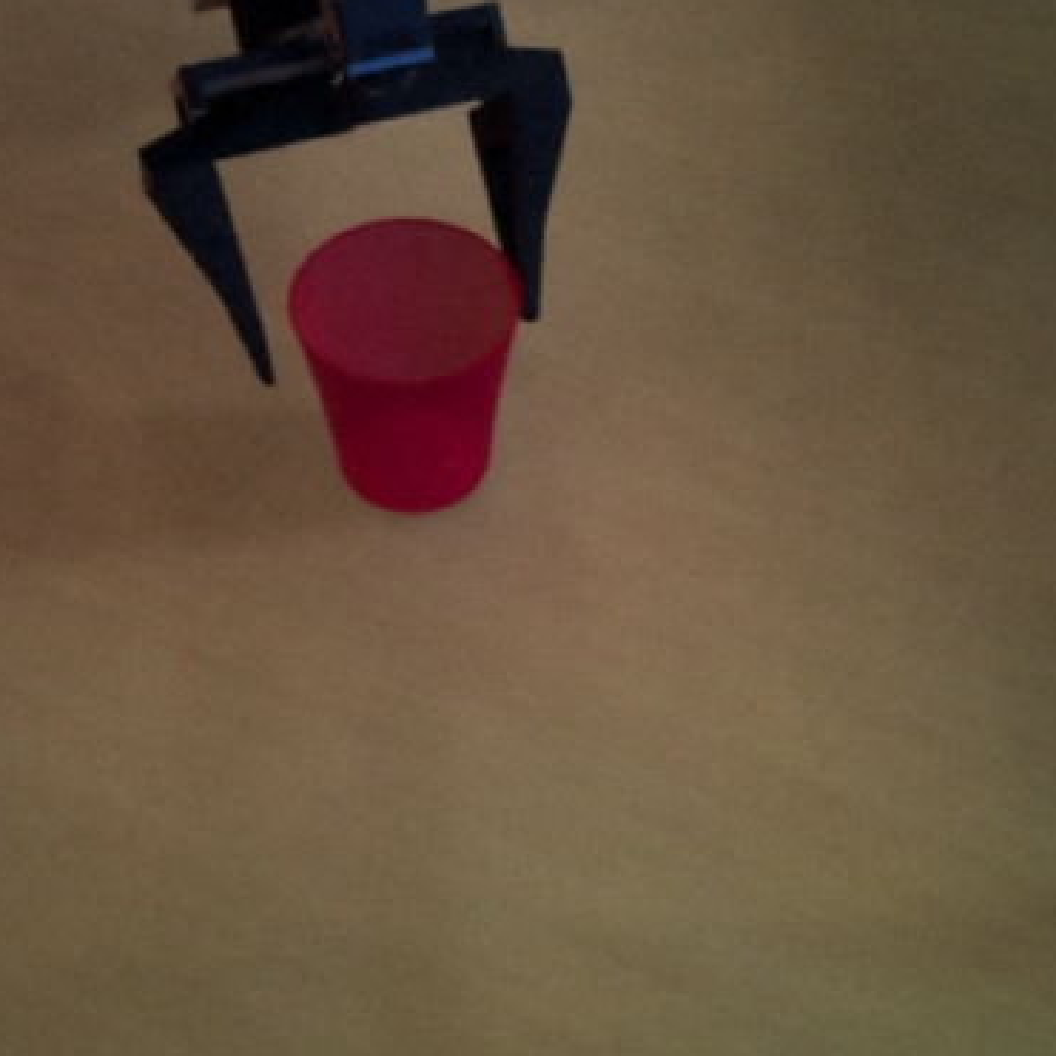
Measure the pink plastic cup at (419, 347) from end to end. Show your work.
Actual span ≈ 10.0 cm
Endpoints: (378, 222), (469, 495)
Span in the image = √((469 - 378)² + (495 - 222)²) = 288 px
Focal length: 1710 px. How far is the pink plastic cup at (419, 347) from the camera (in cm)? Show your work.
Distance from the camera = focal length · actual span / span in the image = 1710 · 10.0 / 288 = 59.4 cm
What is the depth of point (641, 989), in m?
0.51
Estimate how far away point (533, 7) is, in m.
0.79
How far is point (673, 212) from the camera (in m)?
0.71
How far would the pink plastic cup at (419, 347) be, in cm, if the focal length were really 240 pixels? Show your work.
Distance from the camera = focal length · actual span / span in the image = 240 · 10.0 / 288 = 8.3 cm
